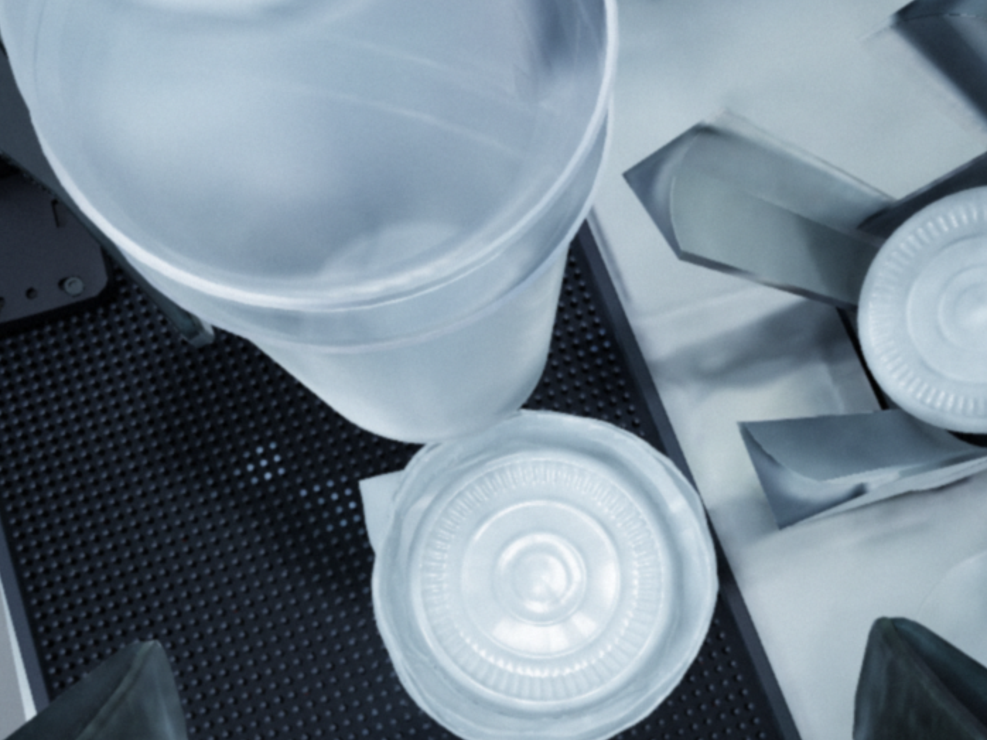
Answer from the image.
The separation between the fingertips and the translucent shaker seen at (436, 327) measures 0.086 meters.
The distance from the camera to pixel (974, 258) is 0.424 meters.
With the gripper as reference, pixel (974, 258) sits to the right.
The TCP must translate sideways to align with pixel (881, 307), by 0.165 meters right.
Counting only the direction the gripper points, pixel (881, 307) is ahead of the jaw tips by 0.335 meters.
